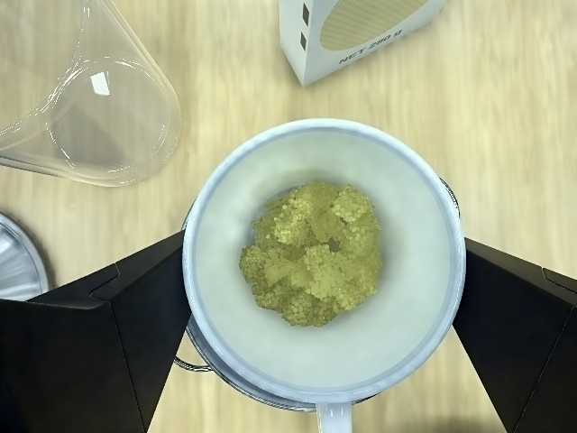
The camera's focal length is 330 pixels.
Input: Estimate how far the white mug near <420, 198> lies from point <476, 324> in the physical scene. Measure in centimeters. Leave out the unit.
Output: 3.6
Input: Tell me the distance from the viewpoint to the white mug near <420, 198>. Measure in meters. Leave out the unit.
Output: 0.096
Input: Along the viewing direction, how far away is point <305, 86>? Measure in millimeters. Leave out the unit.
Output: 204
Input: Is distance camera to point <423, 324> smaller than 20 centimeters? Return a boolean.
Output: True
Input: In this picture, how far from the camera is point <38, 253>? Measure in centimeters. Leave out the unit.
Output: 19.3
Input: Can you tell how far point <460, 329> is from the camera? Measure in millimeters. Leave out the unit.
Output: 90
